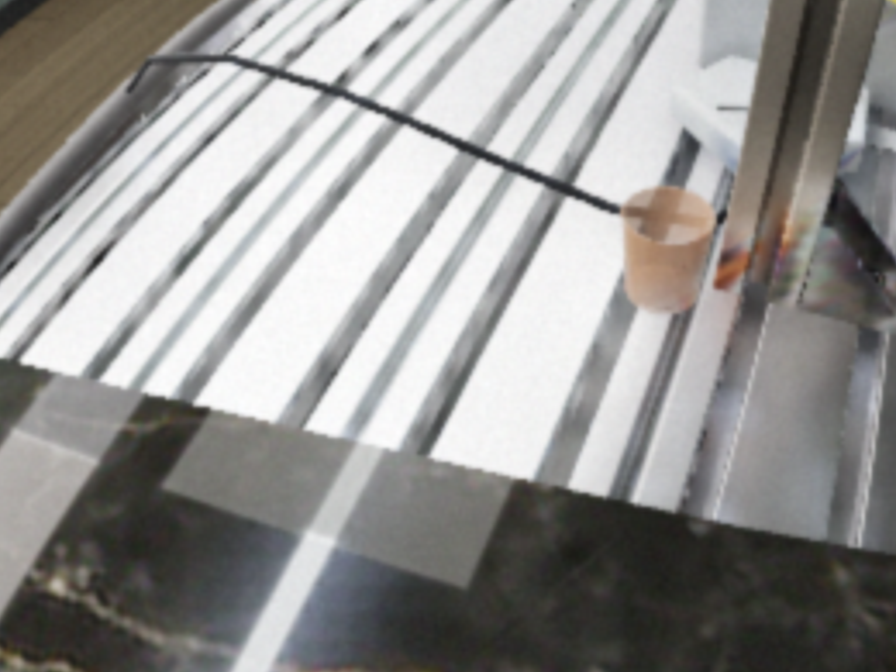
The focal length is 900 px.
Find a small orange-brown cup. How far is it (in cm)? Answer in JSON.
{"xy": [659, 273], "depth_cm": 26.7}
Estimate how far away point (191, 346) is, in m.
0.281
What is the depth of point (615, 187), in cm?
32.4
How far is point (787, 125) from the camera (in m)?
0.242
